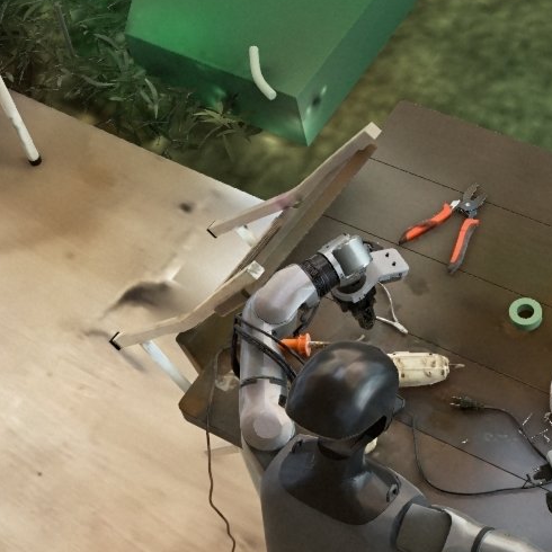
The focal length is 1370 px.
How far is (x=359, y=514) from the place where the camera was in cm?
169.4

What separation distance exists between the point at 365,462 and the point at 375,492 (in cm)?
4.2

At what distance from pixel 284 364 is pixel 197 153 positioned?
195.4cm

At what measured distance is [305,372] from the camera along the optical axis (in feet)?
5.353

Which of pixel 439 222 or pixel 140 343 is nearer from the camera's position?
pixel 439 222

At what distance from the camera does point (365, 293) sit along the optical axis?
2.064 meters

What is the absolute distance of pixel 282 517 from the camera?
176.7 cm

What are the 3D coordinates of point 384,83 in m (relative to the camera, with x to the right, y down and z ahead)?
(0.301, -0.532, 3.763)

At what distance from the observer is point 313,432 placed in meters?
1.616

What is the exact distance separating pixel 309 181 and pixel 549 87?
1365mm

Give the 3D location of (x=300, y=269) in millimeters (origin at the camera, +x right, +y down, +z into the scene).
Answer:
(34, -9, 1924)

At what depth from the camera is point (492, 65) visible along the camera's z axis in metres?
3.732

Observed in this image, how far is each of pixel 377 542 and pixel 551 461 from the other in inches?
11.73

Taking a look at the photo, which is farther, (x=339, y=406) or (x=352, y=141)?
(x=352, y=141)

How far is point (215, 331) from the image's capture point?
8.517 feet

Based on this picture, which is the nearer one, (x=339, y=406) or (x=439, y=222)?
(x=339, y=406)

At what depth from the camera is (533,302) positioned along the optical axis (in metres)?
2.185

